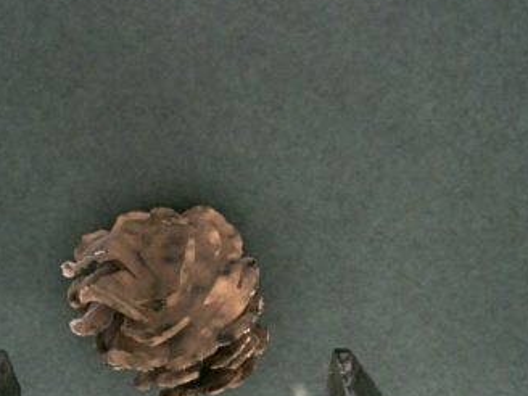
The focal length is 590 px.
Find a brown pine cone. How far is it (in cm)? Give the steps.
Position in the image: (169, 314)
Edge pixels: (72, 320), (260, 291)
Size in pixels = sqrt((260 - 72)**2 + (320 - 291)**2) = 190 px
True size ~ 4.0 cm
Distance from the camera = focal length * true size / size in pixels = 590 * 4.0 / 190 = 12.4 cm
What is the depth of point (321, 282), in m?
0.150
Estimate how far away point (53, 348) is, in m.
0.151
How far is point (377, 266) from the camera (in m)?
0.150
